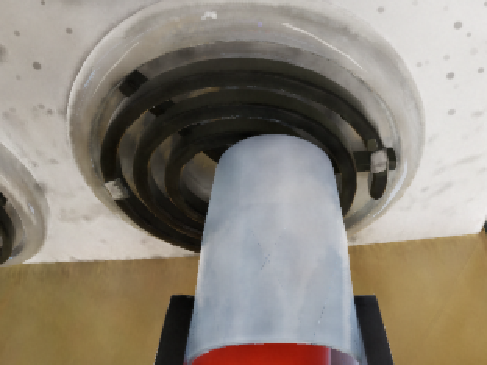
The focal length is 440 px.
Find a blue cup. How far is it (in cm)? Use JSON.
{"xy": [289, 294], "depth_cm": 9.4}
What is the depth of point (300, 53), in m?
0.122
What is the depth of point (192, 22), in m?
0.109
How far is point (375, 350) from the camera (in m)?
0.099
